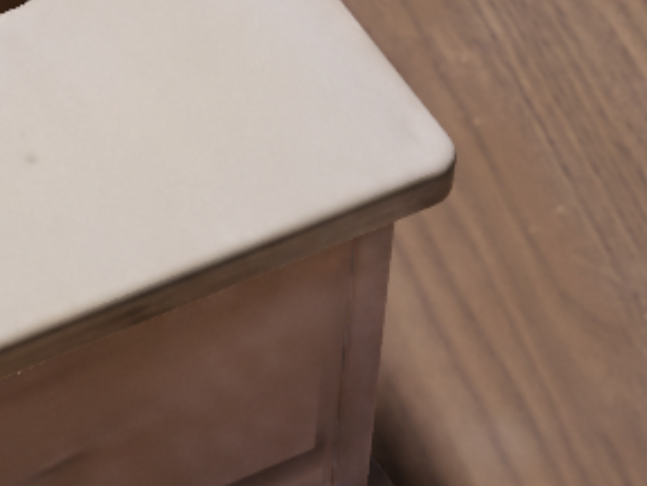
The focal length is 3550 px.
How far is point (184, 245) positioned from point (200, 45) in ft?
0.152

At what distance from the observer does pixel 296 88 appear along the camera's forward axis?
2.022 ft

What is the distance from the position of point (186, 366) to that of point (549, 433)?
0.369ft

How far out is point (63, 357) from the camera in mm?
603

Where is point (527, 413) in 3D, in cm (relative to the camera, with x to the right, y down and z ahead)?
(4.1, 3.4, 71.4)

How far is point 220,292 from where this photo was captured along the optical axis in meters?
0.614

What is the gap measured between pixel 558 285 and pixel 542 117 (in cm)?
4.8

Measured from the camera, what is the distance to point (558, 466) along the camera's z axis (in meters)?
0.706

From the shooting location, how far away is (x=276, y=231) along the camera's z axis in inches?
23.42

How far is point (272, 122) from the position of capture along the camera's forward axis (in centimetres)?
61.1

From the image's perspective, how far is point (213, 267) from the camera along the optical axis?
59.1 centimetres

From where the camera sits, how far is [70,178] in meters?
0.600

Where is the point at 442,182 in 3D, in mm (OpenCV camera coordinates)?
(20, -10, 609)

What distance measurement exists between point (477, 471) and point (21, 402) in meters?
0.129

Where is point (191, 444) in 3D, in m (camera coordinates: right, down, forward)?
(-0.024, 0.036, 0.642)

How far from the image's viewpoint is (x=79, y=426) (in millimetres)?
620
